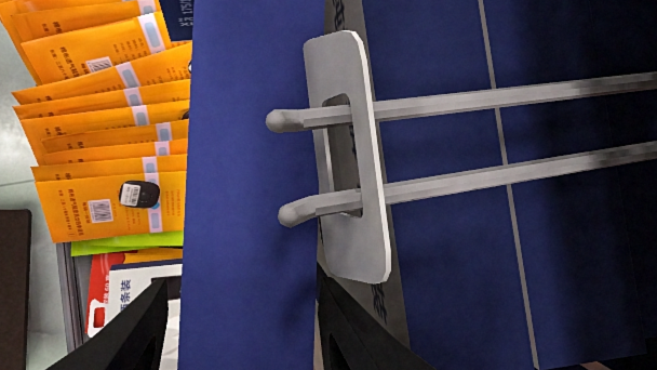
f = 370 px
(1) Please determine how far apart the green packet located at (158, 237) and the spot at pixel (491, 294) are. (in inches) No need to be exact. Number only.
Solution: 19
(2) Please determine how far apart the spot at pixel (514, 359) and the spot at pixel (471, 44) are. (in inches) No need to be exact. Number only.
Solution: 3
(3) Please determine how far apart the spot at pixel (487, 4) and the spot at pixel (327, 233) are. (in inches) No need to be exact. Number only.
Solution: 3
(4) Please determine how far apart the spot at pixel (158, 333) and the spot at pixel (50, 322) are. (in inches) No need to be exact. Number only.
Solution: 27
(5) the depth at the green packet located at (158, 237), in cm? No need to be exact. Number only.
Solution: 49
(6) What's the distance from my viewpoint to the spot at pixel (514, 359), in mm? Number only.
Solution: 110
